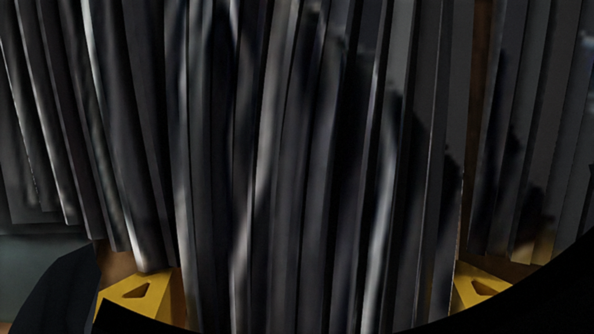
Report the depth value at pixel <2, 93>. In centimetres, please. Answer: 11.5 centimetres
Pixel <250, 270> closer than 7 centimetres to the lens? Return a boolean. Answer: false
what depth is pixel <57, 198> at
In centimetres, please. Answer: 11.2 centimetres
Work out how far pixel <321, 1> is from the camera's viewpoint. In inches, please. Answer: 3.5 inches
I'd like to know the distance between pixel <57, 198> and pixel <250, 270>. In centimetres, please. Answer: 4.9 centimetres
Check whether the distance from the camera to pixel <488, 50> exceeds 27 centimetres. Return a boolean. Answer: false
